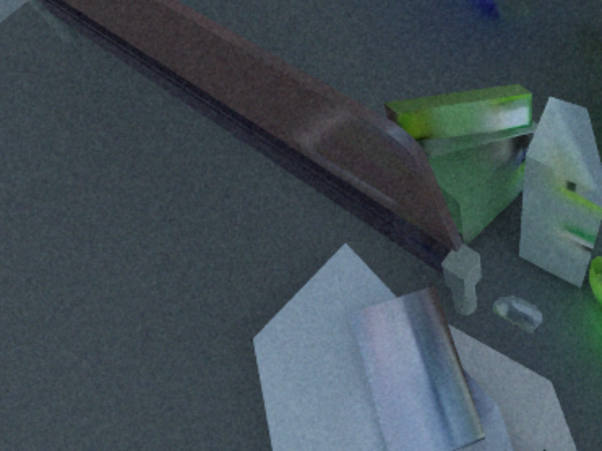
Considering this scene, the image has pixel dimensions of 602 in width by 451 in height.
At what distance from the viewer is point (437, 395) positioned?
591 millimetres

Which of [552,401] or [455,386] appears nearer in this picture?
[455,386]

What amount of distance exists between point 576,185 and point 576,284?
23.1 cm

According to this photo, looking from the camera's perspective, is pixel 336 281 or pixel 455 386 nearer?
pixel 455 386

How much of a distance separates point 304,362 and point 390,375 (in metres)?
0.103

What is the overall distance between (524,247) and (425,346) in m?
0.238

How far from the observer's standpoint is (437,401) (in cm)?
58.9

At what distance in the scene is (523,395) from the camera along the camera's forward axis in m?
0.637

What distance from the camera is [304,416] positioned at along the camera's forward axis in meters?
0.661

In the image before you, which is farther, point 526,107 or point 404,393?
point 526,107

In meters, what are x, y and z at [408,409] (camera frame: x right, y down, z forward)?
(0.096, 0.162, 0.593)

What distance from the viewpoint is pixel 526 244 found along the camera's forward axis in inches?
29.92

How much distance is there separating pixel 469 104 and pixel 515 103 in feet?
0.168

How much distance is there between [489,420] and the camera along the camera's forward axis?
60.8 centimetres

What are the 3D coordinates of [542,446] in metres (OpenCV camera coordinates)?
(0.228, 0.208, 0.618)

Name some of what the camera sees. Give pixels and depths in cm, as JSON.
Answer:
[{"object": "green box", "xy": [460, 120], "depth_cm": 69.7}]

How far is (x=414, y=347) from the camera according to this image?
2.015 feet

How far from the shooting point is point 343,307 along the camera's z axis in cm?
69.1
